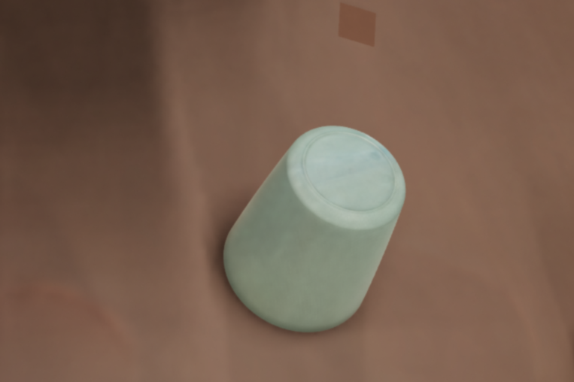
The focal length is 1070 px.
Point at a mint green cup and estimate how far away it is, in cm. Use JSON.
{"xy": [324, 246], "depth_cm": 47.7}
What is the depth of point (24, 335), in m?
0.475
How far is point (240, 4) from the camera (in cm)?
62.8
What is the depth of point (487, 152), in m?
0.639
